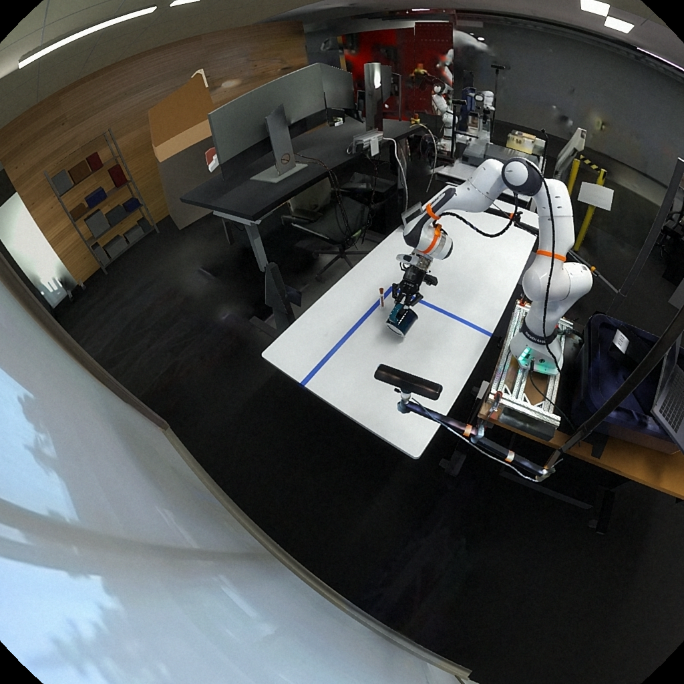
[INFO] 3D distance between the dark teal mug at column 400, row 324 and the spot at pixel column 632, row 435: 98.7cm
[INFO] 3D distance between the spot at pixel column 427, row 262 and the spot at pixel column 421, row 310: 29.3cm
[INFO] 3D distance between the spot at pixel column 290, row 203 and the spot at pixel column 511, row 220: 167.1cm
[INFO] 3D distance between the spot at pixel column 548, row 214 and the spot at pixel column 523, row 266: 86.2cm
